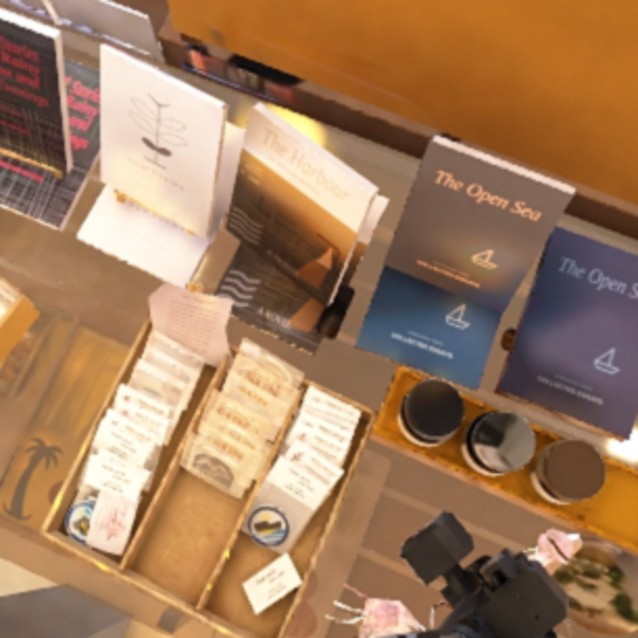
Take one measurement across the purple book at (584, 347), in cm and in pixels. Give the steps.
Real size ≈ 20.6 cm
Endpoints: (560, 418), (619, 248)
Size in pixels = √((619 - 560)² + (418 - 248)²) = 180 px
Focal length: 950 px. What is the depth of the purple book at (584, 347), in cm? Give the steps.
Distance = focal length · real size / size in pixels = 950 · 20.6 / 180 = 108.7 cm
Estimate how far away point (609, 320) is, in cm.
104.8
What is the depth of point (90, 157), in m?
1.138
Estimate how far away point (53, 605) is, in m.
1.502
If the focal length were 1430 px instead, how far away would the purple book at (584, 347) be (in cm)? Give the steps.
Distance = focal length · real size / size in pixels = 1430 · 20.6 / 180 = 163.7 cm
